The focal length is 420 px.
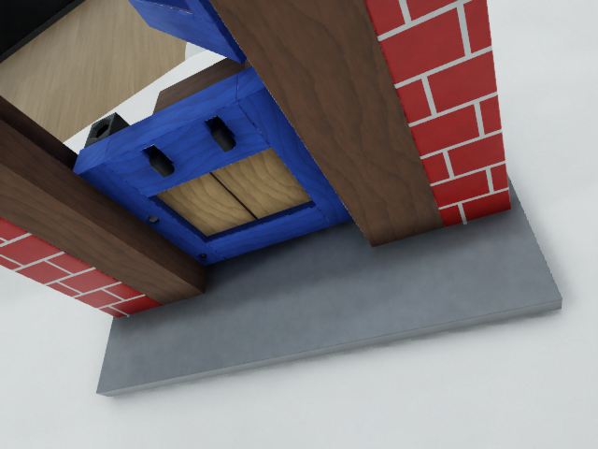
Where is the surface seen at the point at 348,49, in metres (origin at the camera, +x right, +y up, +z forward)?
(0.013, 0.045, 0.108)

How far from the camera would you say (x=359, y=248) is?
0.624 ft

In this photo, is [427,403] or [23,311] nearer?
[427,403]

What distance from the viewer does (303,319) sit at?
18.4 centimetres

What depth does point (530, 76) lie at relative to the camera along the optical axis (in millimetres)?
210

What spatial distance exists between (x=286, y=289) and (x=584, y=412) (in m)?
0.119

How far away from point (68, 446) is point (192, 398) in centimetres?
7.8

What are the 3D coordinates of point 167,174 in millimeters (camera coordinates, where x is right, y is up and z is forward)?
(-50, 19, 159)

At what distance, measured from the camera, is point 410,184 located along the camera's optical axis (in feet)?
0.502

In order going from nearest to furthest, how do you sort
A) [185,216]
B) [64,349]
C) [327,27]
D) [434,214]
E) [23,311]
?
1. [327,27]
2. [434,214]
3. [185,216]
4. [64,349]
5. [23,311]

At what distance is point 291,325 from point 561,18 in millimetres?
210

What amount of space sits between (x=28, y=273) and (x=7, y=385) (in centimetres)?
12.3

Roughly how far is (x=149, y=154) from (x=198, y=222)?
0.160ft

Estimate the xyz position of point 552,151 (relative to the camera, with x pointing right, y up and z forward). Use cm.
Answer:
(11.1, 3.2, 18.4)

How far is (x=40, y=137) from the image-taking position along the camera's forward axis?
0.162 m

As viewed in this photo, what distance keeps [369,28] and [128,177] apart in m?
0.109

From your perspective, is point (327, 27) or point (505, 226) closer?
point (327, 27)

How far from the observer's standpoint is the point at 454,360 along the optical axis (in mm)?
159

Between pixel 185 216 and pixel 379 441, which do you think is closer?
pixel 379 441

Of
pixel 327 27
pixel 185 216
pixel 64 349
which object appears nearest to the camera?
pixel 327 27

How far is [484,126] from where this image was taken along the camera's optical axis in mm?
132

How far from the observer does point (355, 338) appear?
0.555 ft

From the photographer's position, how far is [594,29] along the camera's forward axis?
20.7 centimetres
